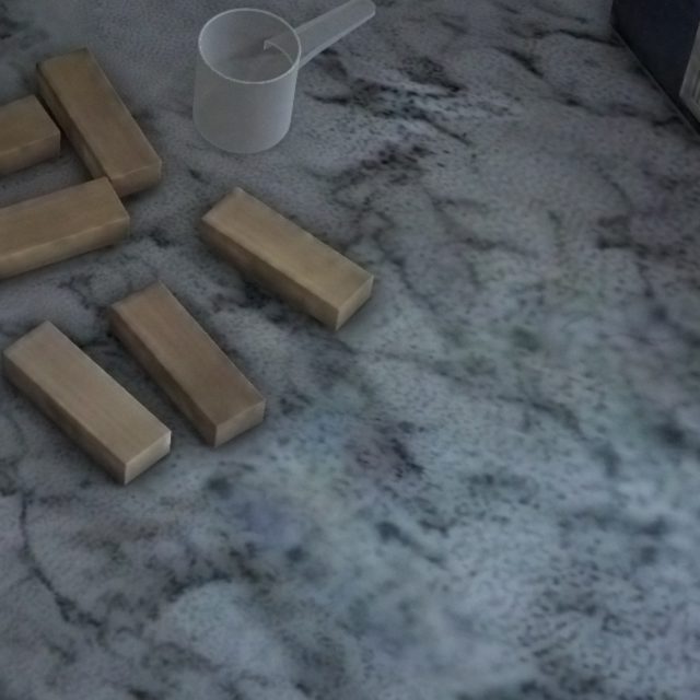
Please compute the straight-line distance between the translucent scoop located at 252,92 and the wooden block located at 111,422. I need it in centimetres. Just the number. 16.9
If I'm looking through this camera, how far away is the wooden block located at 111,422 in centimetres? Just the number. 100.2
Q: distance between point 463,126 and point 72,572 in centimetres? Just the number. 29.7
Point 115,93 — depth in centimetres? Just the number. 110.8
